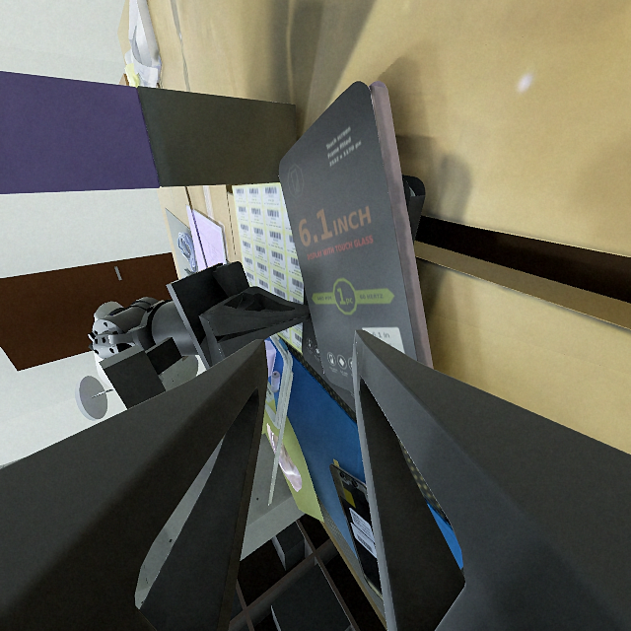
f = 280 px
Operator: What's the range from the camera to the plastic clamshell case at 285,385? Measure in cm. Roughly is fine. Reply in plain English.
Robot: 34 cm.
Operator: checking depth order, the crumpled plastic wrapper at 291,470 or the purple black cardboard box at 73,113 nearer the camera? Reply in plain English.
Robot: It's the purple black cardboard box.
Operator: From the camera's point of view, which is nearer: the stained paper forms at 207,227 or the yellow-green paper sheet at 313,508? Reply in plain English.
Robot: It looks like the yellow-green paper sheet is nearer.
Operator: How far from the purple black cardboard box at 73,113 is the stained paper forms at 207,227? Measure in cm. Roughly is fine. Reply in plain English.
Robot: About 34 cm.
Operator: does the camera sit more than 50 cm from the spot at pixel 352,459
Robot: no
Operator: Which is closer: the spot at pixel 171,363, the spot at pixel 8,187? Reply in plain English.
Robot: the spot at pixel 8,187
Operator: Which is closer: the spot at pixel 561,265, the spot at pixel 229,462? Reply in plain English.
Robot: The nearer one is the spot at pixel 229,462.
